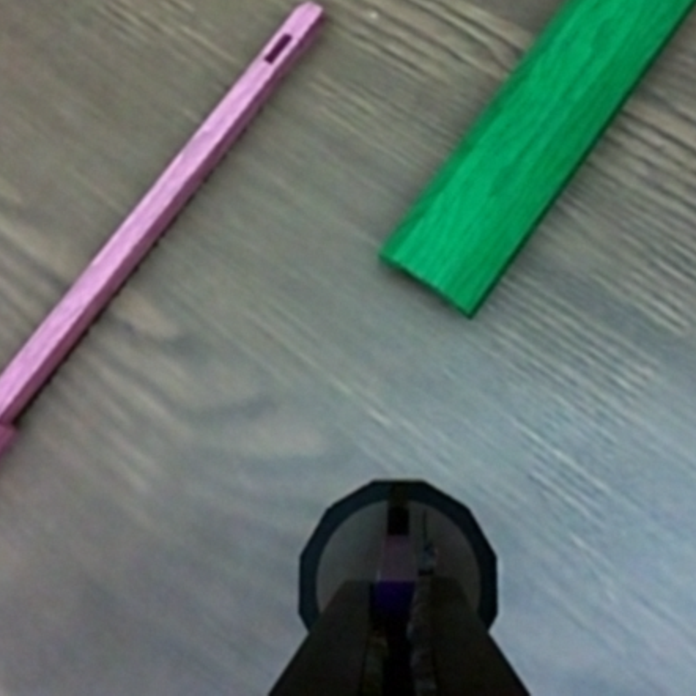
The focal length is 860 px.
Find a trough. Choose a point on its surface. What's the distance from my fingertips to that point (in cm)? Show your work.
Where the fingertips would meet: pixel (397, 623), depth ≈ 10.2 cm
Trough: pixel (485, 233), depth ≈ 27.7 cm
Forward = object depth - fingertip depth = 27.7 - 10.2 = 17.5 cm
Right of the fingertips ≈ 2.9 cm
Down from the fingertips ≈ -4.8 cm
Straight-line distance = √(forward² + right² + down²) = √(17.5² + 2.9² + (-4.8)²) = 18.4 cm
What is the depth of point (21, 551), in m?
0.29
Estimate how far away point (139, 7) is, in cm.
36.6
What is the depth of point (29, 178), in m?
0.34
